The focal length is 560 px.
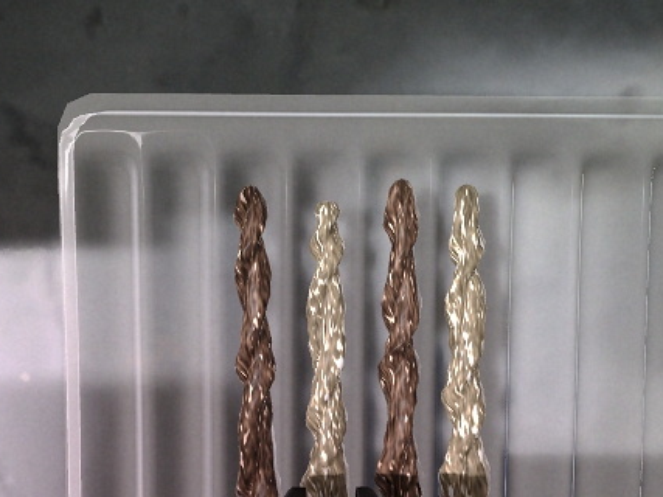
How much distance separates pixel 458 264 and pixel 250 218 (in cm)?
4.2

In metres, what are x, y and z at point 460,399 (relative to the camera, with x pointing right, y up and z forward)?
(0.026, -0.030, 0.111)

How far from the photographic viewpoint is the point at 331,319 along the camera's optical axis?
0.110 meters

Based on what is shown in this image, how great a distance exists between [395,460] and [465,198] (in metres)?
0.053

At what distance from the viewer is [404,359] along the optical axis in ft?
0.363

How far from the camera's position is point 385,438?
11.2 centimetres

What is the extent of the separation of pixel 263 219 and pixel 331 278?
1.8 cm

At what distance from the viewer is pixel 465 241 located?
0.363 feet

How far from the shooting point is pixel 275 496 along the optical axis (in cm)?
11.1

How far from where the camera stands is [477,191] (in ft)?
0.366

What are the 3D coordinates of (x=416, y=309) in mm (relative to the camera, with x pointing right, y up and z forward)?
(17, -12, 110)

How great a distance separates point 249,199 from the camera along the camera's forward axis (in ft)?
0.357

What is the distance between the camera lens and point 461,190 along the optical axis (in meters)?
0.109

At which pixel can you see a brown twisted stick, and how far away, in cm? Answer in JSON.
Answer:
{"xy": [402, 222], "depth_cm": 10.9}

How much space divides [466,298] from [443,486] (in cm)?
3.9

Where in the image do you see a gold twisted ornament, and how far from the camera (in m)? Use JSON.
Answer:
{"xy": [468, 312], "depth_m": 0.110}
